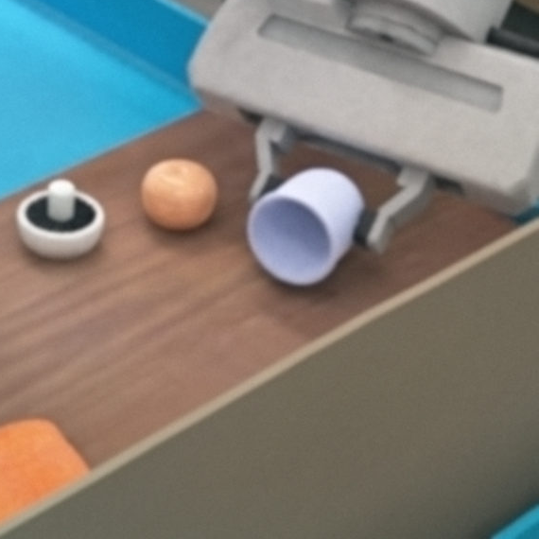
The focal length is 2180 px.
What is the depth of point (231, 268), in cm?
116.9
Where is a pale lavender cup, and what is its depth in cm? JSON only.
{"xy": [321, 228], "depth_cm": 117.1}
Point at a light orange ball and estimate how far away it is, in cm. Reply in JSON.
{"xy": [193, 193], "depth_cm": 117.7}
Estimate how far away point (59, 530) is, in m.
0.763
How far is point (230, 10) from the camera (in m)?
1.188
